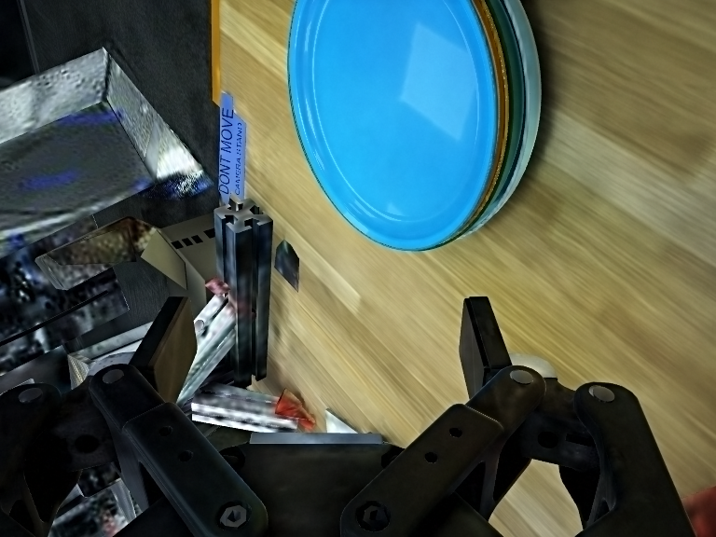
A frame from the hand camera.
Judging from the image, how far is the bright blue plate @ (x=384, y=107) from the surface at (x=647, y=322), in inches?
7.3

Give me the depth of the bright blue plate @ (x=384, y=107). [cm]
34.4

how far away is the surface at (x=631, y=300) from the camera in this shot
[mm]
303

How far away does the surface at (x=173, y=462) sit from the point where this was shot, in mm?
116

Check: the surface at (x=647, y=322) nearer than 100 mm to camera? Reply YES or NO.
NO

